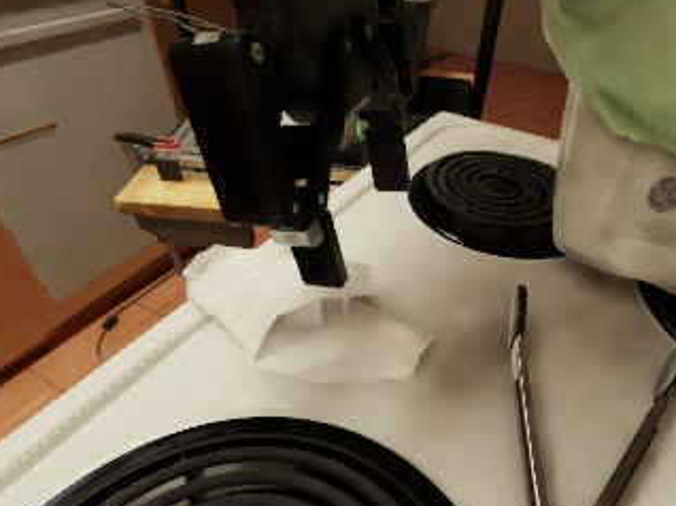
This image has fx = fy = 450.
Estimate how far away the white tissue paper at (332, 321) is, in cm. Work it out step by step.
Real size ~ 16.3 cm
Endpoints: (191, 302), (428, 334)
Size in the image = sqrt((428 - 191)**2 + (334 - 302)**2) = 239 px
Depth = focal length * real size / size in the image = 450 * 16.3 / 239 = 30.7 cm
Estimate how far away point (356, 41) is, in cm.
18.5
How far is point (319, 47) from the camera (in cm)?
16.3
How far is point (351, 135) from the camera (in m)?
0.733
